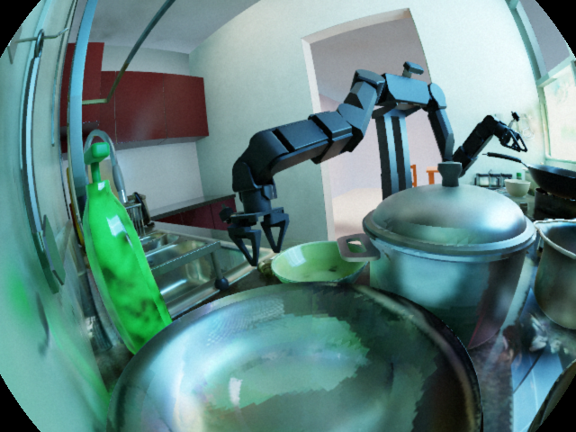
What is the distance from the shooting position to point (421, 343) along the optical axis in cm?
12.7

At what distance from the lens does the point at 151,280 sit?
227 mm

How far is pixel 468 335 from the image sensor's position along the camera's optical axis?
162mm

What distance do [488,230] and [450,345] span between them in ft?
0.355

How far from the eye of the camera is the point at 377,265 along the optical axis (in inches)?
9.72

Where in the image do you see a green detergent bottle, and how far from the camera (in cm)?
(104,240), 18.1 cm

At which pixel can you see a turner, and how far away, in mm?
(35, 221), 89 mm

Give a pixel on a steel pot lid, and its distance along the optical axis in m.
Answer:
[445, 211], 0.180 m

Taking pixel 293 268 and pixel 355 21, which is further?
pixel 355 21

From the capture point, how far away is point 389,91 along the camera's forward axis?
2.372 feet

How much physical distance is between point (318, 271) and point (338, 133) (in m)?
0.295

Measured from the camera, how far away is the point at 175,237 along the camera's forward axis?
0.896 metres

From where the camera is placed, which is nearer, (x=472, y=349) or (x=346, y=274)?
(x=472, y=349)

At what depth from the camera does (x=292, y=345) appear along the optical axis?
0.634 ft

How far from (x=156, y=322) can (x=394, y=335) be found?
0.838 ft

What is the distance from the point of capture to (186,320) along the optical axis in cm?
17.9

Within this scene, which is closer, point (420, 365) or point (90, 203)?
point (420, 365)

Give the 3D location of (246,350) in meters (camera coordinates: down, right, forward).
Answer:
(0.127, -0.040, 0.186)

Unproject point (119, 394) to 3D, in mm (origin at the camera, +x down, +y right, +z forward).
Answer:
(119, -113, 87)

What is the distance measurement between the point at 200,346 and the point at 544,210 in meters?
1.047

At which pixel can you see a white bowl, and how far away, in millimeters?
(523,188), 667 millimeters
